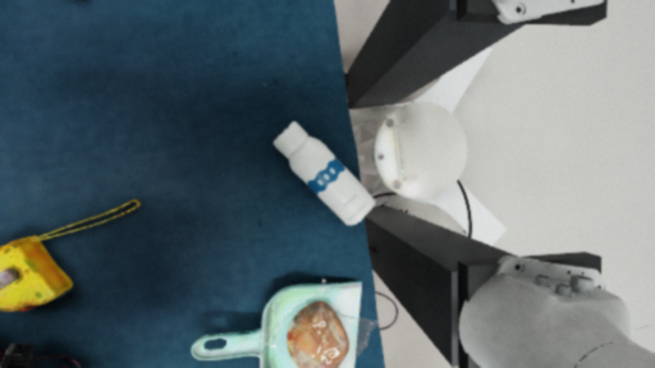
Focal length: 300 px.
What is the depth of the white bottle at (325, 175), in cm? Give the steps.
Actual size ≈ 11.2 cm
Opposite edges: (298, 147), (364, 216)
Size in pixels = sqrt((364 - 298)^2 + (216 - 147)^2) = 95 px
Depth = focal length * actual size / size in pixels = 300 * 11.2 / 95 = 35.4 cm
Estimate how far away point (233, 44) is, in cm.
37.1
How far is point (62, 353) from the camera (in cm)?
36.5
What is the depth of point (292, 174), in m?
0.39
